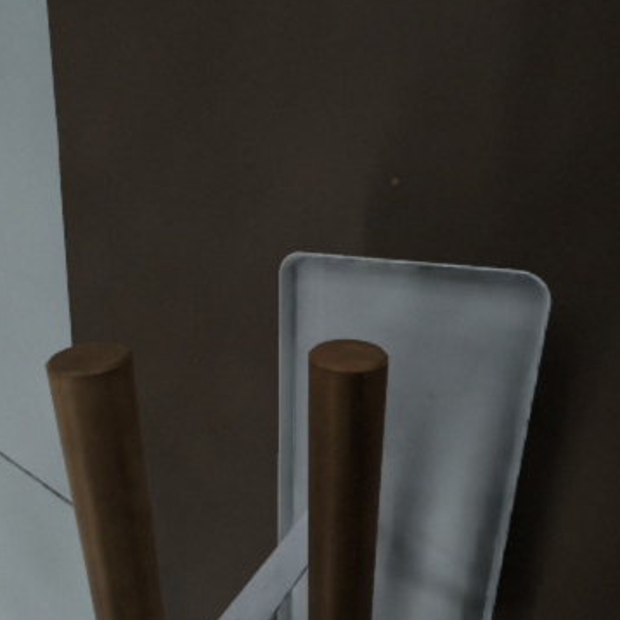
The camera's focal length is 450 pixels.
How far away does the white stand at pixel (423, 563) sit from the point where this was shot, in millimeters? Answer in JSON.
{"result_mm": 212}
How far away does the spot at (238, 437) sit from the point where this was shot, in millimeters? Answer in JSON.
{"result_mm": 328}
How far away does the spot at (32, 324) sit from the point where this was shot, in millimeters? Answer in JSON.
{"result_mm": 438}
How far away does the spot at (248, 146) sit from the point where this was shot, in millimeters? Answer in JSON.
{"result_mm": 268}
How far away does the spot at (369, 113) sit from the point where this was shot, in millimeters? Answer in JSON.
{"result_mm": 231}
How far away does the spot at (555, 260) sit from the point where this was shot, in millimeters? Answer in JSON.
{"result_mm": 209}
